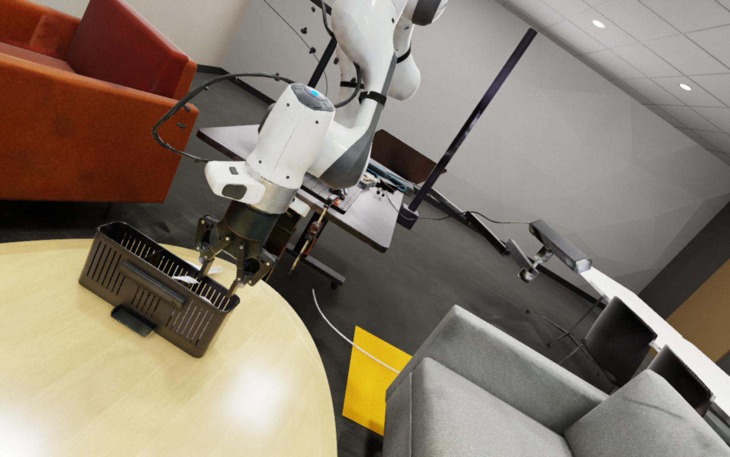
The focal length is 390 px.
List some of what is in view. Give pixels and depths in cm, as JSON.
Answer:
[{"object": "black container", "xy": [169, 295], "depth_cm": 63.7}]

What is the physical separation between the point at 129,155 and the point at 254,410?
1.215 meters

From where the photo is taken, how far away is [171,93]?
1520 mm

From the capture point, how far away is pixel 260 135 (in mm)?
542

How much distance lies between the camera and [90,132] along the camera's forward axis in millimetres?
1303

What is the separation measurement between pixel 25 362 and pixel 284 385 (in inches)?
15.19

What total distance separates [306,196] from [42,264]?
56.7 centimetres

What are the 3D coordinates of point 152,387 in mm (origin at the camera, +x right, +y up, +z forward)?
(-323, -241, 590)

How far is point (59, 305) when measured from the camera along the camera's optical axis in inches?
24.34

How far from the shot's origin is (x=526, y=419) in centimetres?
135.4

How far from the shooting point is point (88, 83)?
47.92 inches

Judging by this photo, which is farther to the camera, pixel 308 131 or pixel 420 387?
pixel 420 387

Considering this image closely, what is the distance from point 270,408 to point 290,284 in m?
1.413

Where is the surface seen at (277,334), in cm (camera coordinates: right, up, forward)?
(-18.8, -22.8, 83.5)

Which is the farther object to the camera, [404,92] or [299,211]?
[404,92]

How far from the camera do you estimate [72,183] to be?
1367 millimetres

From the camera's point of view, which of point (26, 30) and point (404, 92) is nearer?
point (404, 92)

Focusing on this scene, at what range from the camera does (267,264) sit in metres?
0.613
